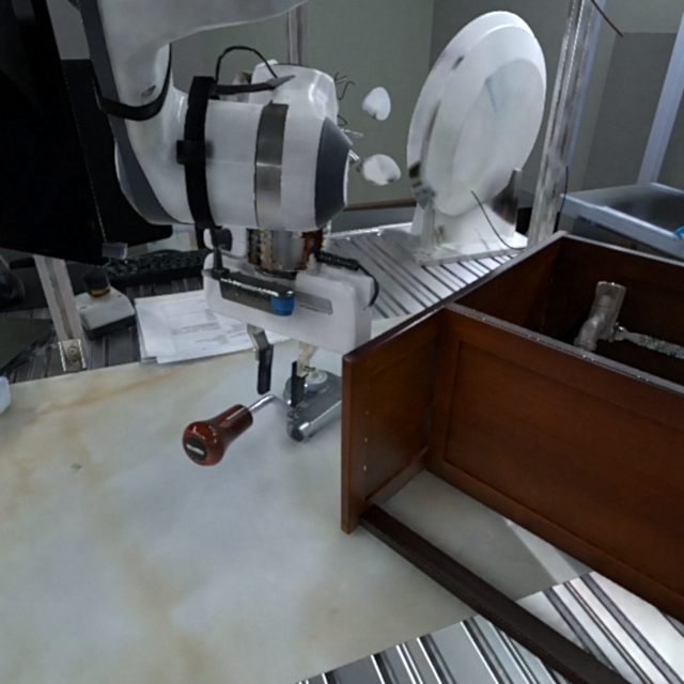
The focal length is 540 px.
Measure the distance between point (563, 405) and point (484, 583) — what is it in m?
0.163

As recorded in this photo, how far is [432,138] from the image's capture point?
96.7 centimetres

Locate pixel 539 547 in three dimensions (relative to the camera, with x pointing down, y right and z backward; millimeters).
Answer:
(191, 183, -502)

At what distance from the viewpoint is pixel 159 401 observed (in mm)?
697

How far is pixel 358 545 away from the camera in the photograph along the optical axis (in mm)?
504

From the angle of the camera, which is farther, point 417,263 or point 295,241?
point 417,263

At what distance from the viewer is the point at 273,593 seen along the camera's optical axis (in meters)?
0.461

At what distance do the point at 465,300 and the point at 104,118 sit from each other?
1.475 meters

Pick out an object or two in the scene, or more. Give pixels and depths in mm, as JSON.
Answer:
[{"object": "grey mechanism", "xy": [323, 392], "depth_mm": 676}]

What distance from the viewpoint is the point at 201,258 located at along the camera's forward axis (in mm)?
1058

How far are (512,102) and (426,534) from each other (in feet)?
2.731

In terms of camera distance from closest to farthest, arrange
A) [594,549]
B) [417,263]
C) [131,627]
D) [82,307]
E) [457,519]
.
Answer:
[131,627], [594,549], [457,519], [82,307], [417,263]

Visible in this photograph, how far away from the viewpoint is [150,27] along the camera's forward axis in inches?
10.33

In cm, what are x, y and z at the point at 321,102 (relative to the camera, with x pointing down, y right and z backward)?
(-19.9, -1.7, -44.9)

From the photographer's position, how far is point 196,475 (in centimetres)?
58.2

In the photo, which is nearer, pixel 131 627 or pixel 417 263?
pixel 131 627

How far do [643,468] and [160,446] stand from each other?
1.600 ft

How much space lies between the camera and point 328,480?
1.890ft
